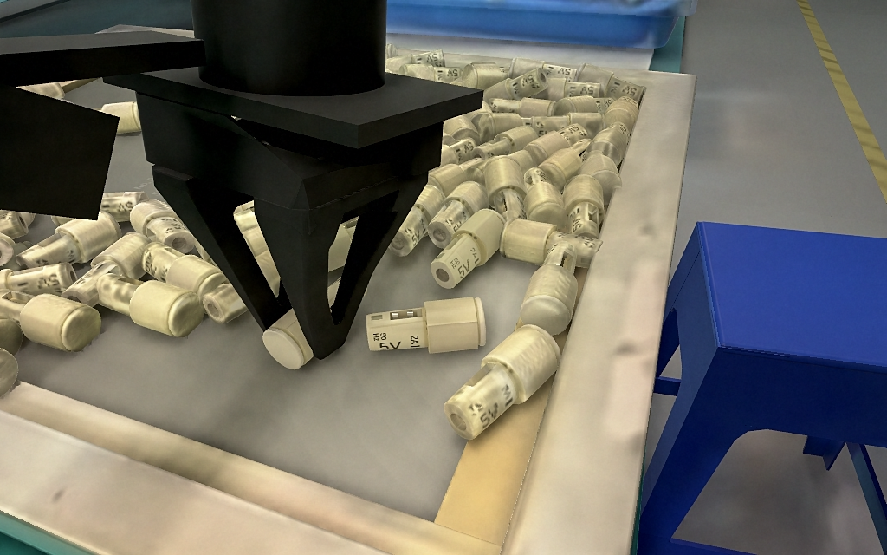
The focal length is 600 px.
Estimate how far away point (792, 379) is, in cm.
59.3
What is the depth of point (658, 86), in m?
0.400
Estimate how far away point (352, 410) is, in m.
0.213
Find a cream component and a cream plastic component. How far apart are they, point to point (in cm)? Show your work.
Cream component: pixel (471, 413), depth ≈ 18.6 cm
Cream plastic component: pixel (284, 331), depth ≈ 22.0 cm
Gap in the image plane ≈ 7.1 cm
Depth gap = 22.0 − 18.6 = 3.4 cm
Distance = √(gap in the image plane² + depth gap²) = √(7.1² + 3.4²) = 7.9 cm
